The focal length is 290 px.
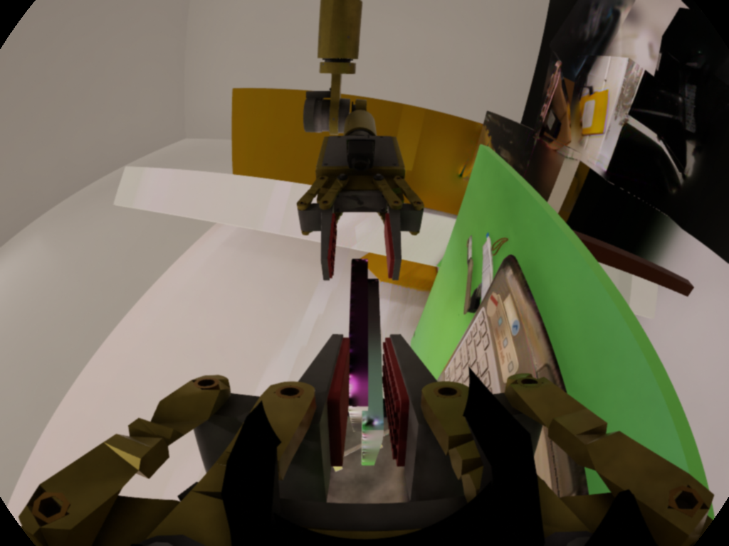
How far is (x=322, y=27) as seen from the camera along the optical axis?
0.335 meters

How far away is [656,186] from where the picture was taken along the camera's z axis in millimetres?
356

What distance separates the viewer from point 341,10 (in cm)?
31.1

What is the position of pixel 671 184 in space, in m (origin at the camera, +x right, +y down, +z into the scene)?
(0.572, -0.165, 0.315)

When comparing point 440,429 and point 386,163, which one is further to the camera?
point 386,163

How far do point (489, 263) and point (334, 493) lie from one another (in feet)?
1.054

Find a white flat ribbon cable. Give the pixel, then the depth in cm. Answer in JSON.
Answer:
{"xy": [485, 268], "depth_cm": 33.6}

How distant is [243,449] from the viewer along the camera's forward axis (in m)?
0.014

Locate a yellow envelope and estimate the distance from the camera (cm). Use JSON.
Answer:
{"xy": [589, 114], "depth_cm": 42.3}

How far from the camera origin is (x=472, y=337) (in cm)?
27.5

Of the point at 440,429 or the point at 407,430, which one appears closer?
the point at 440,429

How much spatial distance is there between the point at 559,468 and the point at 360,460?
0.253m

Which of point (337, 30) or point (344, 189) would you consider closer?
point (344, 189)

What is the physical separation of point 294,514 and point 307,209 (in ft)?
0.786

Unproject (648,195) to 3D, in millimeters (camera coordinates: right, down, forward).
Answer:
(559, -154, 374)

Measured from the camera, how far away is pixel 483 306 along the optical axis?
264 millimetres

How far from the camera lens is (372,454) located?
13.0 cm

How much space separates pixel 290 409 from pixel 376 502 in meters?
0.301

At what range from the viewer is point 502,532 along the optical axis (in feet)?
0.036
